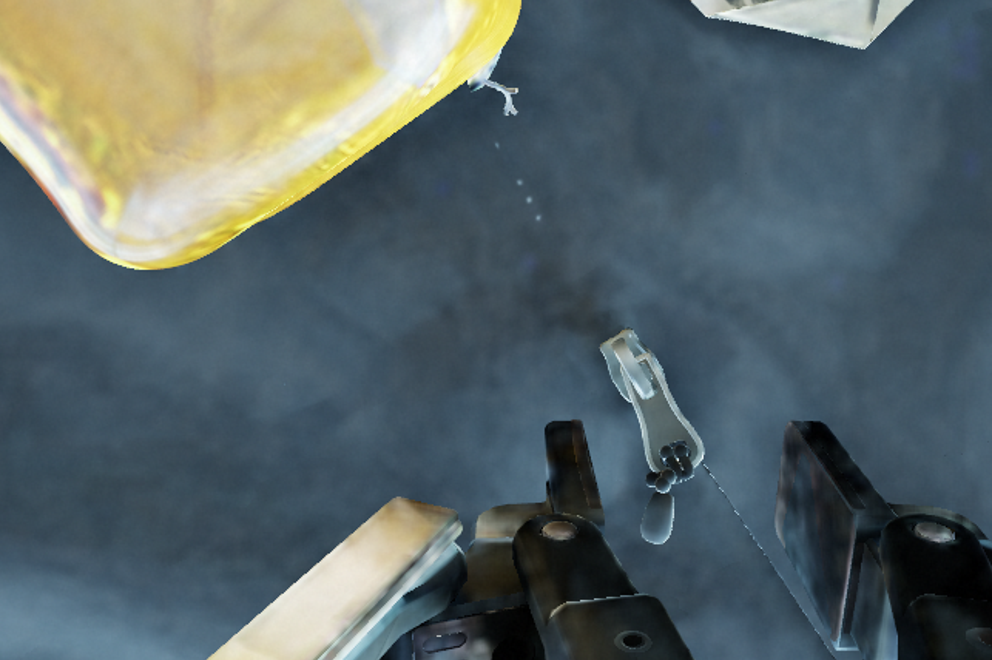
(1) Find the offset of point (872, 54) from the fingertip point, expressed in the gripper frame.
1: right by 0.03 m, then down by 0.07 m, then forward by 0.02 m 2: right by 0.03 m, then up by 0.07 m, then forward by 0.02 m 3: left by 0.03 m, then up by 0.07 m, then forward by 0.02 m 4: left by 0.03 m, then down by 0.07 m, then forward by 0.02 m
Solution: 2: right by 0.03 m, then up by 0.07 m, then forward by 0.02 m
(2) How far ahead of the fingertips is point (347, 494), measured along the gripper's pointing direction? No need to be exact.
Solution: 0.02 m
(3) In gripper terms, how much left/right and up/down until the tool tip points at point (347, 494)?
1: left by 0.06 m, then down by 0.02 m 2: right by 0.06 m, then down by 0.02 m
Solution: 1: left by 0.06 m, then down by 0.02 m
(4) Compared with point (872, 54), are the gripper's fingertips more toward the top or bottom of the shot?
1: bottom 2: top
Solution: 1: bottom
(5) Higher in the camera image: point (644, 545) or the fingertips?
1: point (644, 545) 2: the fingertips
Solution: 2: the fingertips
